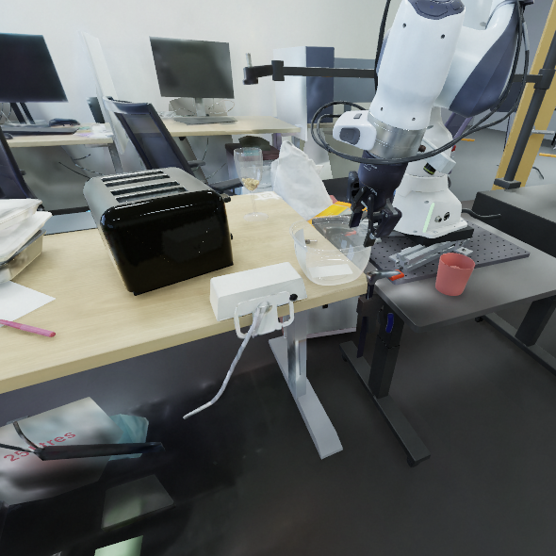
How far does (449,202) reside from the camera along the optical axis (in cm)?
76.1

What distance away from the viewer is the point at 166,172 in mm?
851

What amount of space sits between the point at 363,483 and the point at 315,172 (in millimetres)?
1329

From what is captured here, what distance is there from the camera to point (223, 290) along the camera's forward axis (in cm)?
62.8

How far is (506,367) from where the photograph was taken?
134.6 cm

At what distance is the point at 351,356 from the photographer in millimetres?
1376

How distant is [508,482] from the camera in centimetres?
94.2

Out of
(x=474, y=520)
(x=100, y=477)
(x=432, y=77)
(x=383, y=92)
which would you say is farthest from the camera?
(x=100, y=477)

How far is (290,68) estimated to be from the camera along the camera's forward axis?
2.850 feet

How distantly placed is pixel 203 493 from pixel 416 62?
1.253 meters

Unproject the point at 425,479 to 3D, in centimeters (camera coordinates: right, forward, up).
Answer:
(52.3, 99.0, -70.4)

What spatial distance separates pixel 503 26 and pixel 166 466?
1424 mm

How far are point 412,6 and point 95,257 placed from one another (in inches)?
33.28

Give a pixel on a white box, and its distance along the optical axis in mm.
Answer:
(270, 288), 641 mm

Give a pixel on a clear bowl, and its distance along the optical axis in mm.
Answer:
(318, 239), 810 mm

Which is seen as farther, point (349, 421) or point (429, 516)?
point (349, 421)

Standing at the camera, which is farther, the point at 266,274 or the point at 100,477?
the point at 100,477

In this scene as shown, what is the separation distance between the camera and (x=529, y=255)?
80.6 cm

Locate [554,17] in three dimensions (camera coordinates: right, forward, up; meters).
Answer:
(1.413, 1.485, 1.304)
